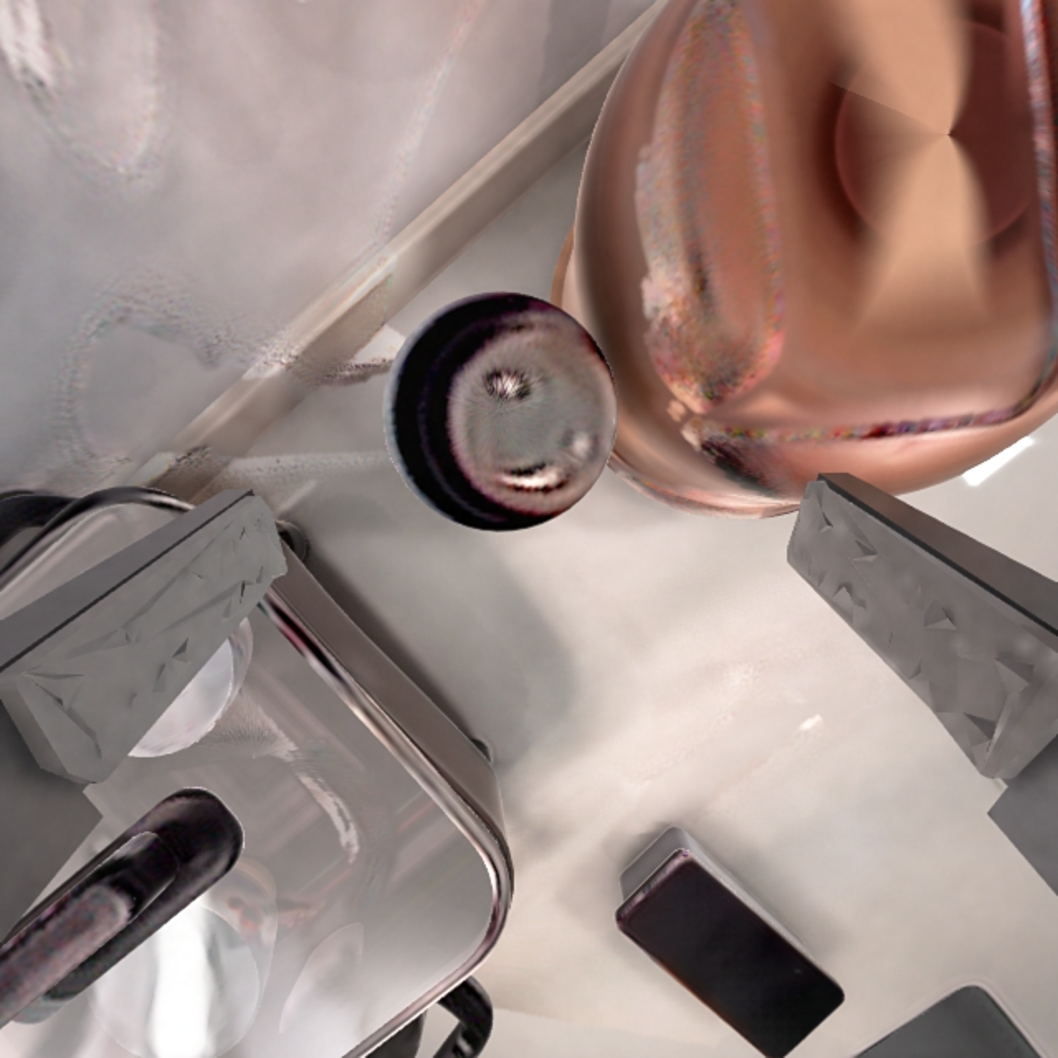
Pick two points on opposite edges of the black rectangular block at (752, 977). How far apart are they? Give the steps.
Real span ≈ 16.8 cm
Opposite edges: (643, 881), (813, 1030)
Span in pixels = sqrt((813 - 643)^2 + (1030 - 881)^2) = 226 px
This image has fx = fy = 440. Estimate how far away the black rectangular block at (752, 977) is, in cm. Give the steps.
Distance = focal length * real span / span in pixels = 440 * 16.8 / 226 = 32.7 cm
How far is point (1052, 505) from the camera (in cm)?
32.9
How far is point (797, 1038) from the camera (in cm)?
32.3
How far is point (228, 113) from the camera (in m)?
0.169
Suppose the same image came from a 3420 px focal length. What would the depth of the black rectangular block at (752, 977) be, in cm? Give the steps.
Distance = focal length * real span / span in pixels = 3420 * 16.8 / 226 = 254.2 cm
